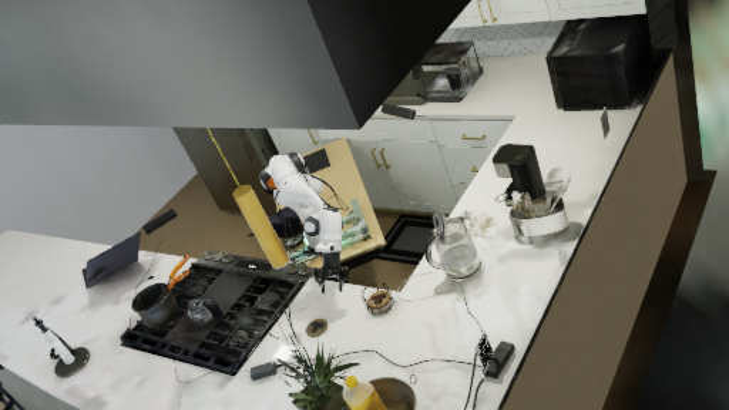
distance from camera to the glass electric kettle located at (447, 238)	2.90 m
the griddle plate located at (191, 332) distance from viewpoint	3.32 m
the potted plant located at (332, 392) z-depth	2.57 m
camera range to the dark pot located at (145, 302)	3.50 m
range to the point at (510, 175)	3.16 m
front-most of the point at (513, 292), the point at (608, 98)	the point at (513, 292)
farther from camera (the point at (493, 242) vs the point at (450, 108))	the point at (450, 108)
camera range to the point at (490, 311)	2.83 m
